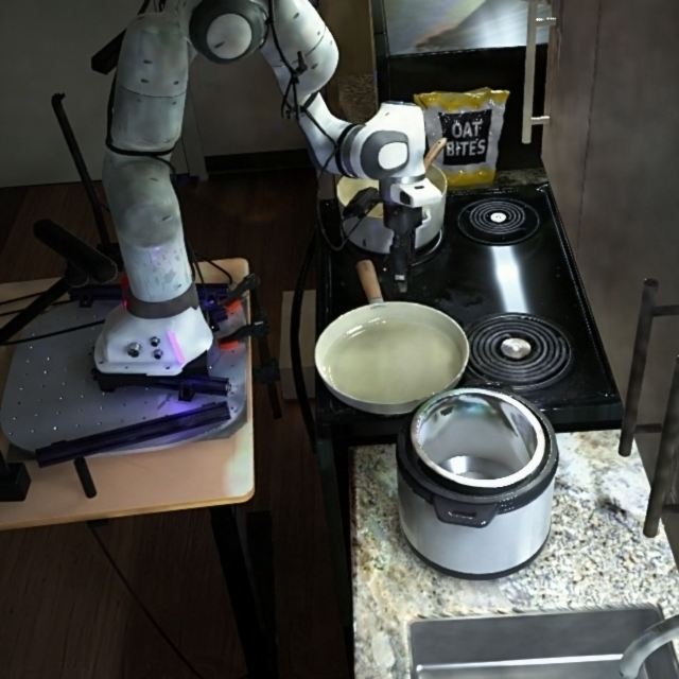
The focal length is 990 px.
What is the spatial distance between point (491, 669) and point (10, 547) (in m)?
1.687

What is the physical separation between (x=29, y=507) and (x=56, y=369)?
33.4 cm

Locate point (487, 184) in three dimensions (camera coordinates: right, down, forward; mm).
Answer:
(363, -381, 2433)

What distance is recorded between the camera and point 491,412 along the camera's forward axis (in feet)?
5.350

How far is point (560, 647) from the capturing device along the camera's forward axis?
1.607 metres

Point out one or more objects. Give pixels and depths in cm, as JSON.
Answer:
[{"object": "pan", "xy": [399, 373], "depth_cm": 186.0}, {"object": "silver container", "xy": [501, 438], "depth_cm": 165.7}]

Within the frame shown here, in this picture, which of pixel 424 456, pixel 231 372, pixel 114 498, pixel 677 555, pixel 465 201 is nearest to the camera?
pixel 677 555

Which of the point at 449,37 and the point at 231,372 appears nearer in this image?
the point at 231,372

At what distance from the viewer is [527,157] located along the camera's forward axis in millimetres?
2472

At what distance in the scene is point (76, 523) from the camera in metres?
2.867

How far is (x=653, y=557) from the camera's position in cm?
159.9

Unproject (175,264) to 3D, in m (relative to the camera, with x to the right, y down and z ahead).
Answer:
(-0.286, -0.130, 1.730)

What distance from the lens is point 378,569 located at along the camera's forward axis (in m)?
1.624

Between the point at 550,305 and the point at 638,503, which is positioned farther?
the point at 550,305

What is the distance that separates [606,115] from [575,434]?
0.890 metres

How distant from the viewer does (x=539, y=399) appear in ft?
5.964

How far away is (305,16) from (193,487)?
79.1cm

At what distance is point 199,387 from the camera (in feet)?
6.019
